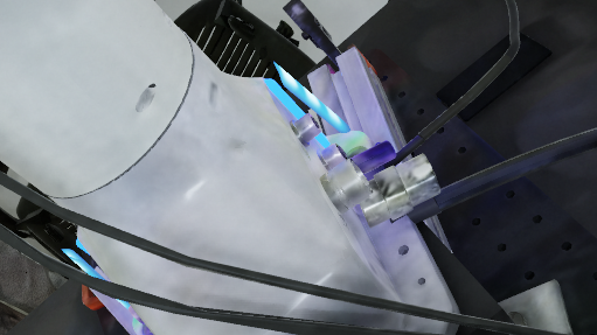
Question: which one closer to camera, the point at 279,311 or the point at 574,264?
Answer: The point at 279,311.

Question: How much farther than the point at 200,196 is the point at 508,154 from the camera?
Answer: 152 mm.

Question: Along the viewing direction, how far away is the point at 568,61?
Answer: 567 mm.

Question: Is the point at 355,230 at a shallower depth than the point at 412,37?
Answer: Yes.

